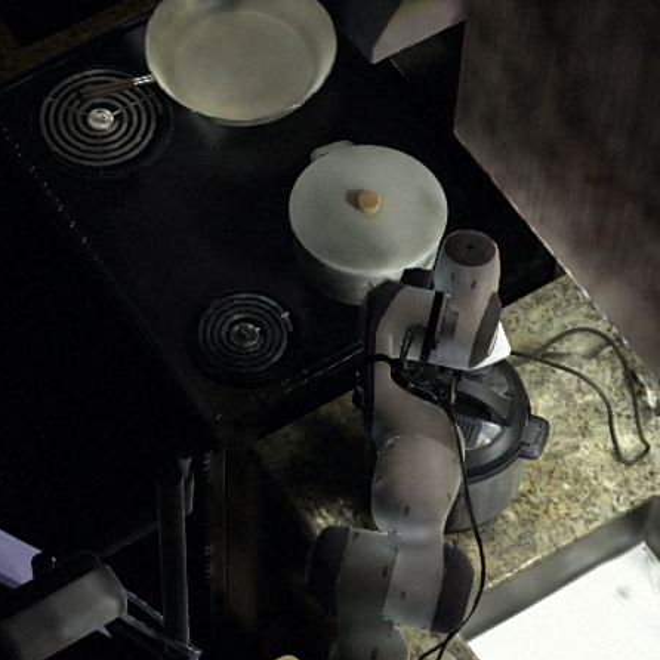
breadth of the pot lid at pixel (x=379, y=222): 0.24 metres.
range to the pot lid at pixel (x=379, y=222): 4.21 metres.
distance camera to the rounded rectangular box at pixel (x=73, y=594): 3.76 metres.
